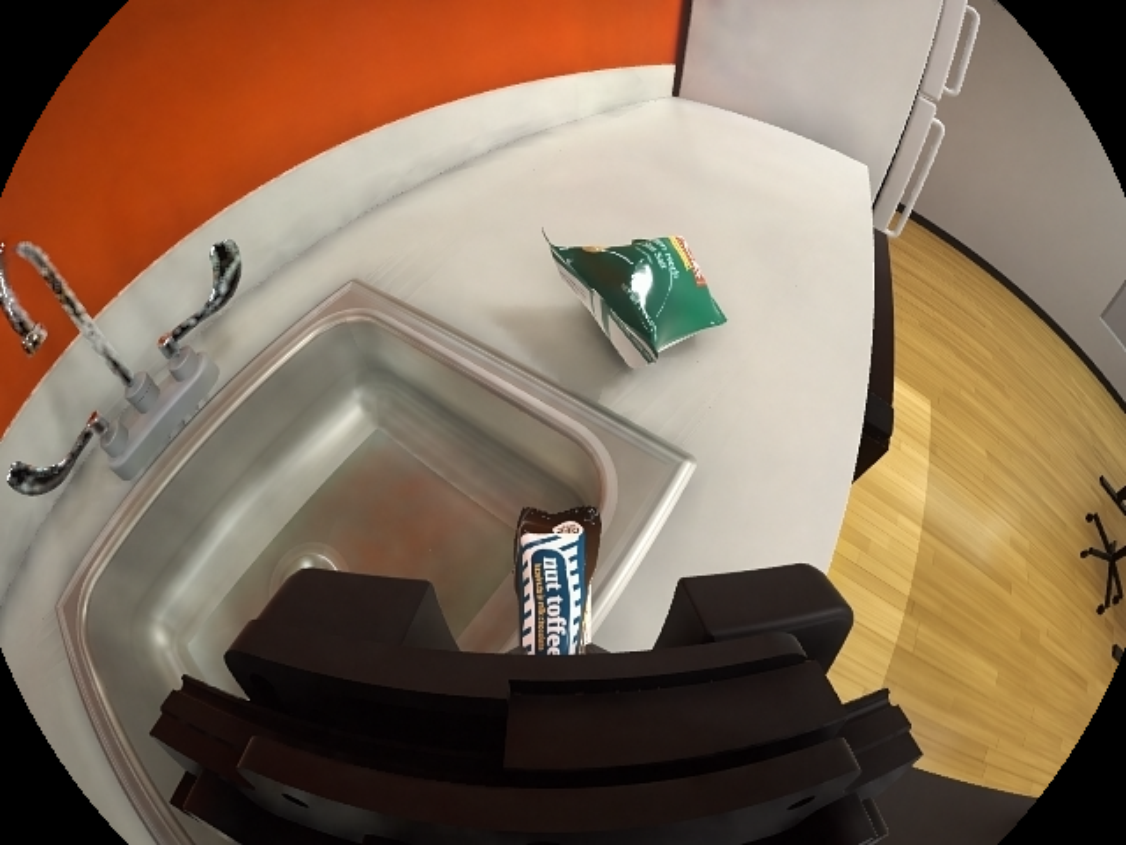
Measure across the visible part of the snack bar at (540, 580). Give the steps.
Actual span ≈ 2.8 cm
Opposite edges: (513, 580), (590, 580)
Span in pixels = 590 − 513 = 77 px
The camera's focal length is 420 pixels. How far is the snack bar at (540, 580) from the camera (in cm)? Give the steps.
Depth = focal length × actual span ÷ span in pixels = 420 × 2.8 ÷ 77 = 15.3 cm
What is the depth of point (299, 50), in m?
0.255
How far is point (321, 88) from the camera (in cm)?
30.9
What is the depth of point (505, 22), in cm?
43.2
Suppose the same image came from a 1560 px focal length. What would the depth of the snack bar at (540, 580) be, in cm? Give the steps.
Depth = focal length × actual span ÷ span in pixels = 1560 × 2.8 ÷ 77 = 56.7 cm
